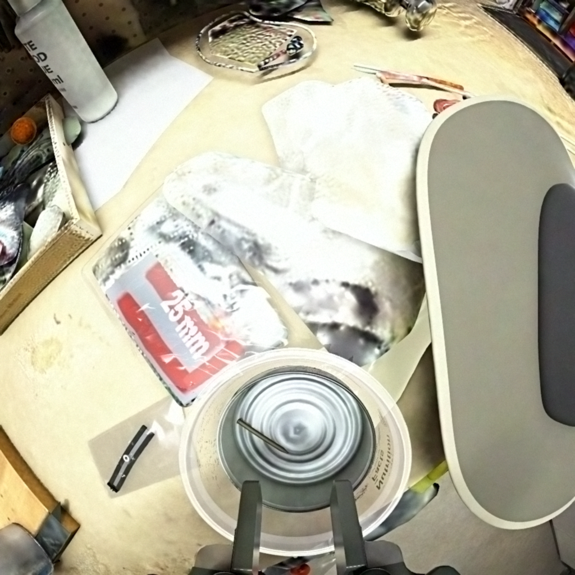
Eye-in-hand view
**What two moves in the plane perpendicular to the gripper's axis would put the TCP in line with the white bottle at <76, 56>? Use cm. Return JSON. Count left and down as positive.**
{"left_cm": 20.0, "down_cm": -25.3}

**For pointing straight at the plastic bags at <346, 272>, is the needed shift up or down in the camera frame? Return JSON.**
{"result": "up"}

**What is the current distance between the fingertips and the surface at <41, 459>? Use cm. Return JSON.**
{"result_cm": 26.5}

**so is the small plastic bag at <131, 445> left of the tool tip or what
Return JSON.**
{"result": true}

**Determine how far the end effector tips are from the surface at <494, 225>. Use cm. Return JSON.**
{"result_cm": 16.4}

